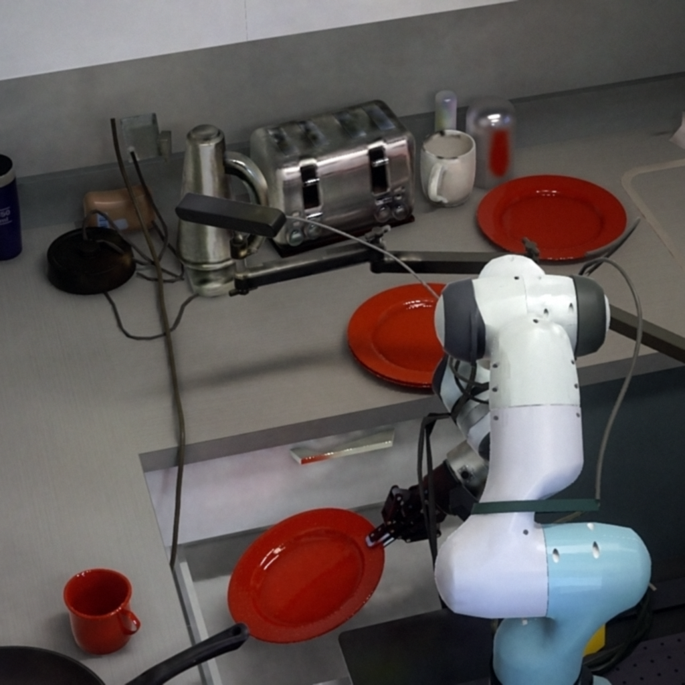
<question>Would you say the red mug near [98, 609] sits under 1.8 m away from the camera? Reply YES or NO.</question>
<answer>NO.</answer>
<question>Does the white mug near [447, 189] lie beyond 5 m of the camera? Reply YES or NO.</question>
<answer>NO.</answer>
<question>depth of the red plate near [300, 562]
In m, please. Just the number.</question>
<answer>2.78</answer>
